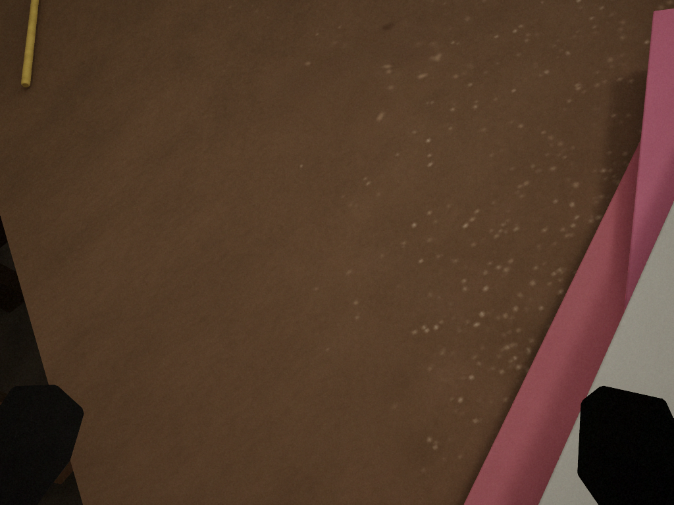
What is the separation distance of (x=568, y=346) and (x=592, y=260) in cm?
3.4

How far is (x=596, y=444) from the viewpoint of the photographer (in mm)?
116

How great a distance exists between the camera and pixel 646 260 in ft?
0.89

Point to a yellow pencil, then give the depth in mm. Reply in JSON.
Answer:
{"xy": [29, 43], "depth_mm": 568}

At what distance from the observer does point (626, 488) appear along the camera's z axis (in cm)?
10.7

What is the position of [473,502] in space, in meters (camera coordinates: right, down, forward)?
(0.048, 0.087, 0.279)

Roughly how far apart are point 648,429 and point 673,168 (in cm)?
20.2

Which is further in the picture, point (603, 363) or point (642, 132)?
point (642, 132)

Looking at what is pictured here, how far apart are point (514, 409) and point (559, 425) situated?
0.055 ft

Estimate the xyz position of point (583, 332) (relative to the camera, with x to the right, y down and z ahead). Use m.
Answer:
(0.089, 0.029, 0.286)

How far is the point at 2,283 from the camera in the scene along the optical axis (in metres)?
1.57

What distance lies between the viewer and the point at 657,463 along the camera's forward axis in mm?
99

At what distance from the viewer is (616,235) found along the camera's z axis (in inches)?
11.64

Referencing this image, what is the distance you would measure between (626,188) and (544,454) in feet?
0.34

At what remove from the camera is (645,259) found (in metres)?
0.27

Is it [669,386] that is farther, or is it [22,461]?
[669,386]

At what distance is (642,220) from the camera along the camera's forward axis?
277mm

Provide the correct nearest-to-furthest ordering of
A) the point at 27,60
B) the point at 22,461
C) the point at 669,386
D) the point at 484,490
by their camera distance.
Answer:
the point at 22,461 < the point at 669,386 < the point at 484,490 < the point at 27,60
